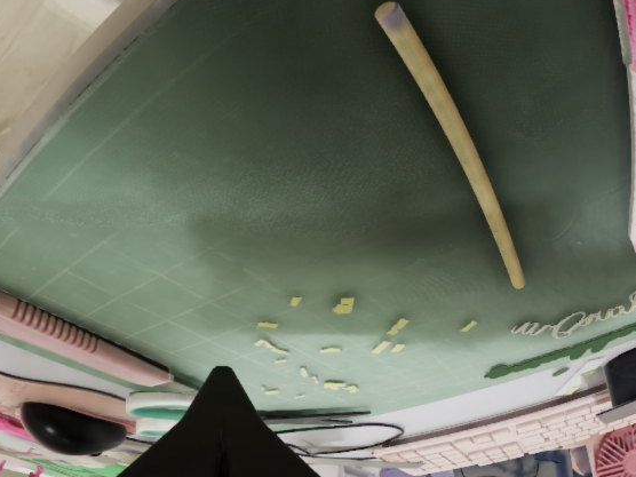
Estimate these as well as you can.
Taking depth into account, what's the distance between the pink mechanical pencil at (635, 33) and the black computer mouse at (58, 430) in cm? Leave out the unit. 37.0
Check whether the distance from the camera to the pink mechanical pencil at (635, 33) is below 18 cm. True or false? true
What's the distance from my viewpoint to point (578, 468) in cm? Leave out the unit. 53.6
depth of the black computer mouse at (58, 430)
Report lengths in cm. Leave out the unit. 26.6
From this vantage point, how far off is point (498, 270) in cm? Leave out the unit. 16.7
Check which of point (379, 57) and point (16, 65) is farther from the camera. point (16, 65)
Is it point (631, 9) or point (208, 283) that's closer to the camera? point (631, 9)
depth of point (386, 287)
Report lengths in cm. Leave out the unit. 17.1
